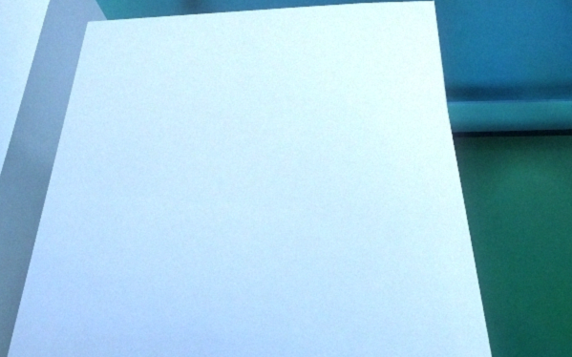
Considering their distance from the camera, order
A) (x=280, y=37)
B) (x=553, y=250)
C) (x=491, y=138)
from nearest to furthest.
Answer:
(x=280, y=37), (x=553, y=250), (x=491, y=138)

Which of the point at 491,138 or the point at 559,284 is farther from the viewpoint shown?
the point at 491,138

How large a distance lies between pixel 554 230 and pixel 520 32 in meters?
0.22

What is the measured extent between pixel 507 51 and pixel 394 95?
56.2 centimetres

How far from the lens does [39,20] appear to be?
0.884 feet

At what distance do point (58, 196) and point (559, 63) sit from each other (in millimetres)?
609

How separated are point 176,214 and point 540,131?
0.54 m

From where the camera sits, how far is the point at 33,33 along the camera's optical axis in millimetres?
265

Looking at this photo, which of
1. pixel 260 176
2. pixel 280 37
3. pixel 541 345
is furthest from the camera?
pixel 541 345

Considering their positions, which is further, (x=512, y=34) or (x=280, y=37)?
(x=512, y=34)

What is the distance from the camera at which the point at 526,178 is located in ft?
1.96

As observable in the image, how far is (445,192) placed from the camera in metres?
0.14

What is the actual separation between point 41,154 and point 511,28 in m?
0.55

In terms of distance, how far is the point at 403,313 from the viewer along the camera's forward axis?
0.409 feet

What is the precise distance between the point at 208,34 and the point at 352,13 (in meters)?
0.03

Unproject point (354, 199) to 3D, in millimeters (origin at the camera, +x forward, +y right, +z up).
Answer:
(140, 13, -4)

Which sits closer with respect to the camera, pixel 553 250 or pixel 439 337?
pixel 439 337

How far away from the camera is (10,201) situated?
231 millimetres

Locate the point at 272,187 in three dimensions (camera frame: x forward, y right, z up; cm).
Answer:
(14.3, -0.3, -0.2)

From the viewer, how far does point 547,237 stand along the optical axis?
565 mm

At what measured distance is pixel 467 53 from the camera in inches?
26.53

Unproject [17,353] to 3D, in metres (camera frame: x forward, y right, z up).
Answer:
(0.126, -0.046, -0.030)

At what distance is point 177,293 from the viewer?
0.13 m
